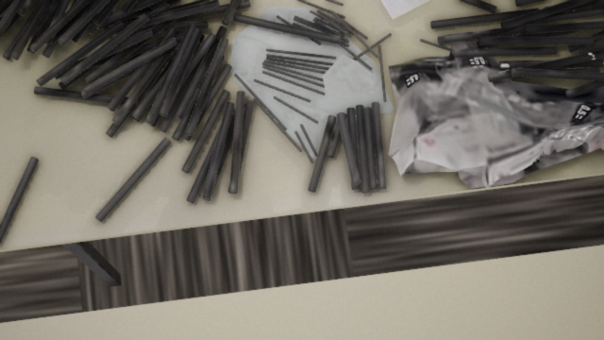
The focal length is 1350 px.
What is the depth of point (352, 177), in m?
1.75
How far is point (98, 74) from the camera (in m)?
1.77
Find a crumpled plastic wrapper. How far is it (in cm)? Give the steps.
Position in the image: (442, 144)
Edge pixels: (390, 157), (457, 143)
Size in the image = √((457 - 390)² + (157 - 143)²) = 68 px
True size ≈ 8.8 cm
Depth = focal length × true size / size in the image = 1350 × 8.8 / 68 = 174.7 cm
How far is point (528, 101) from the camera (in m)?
1.77
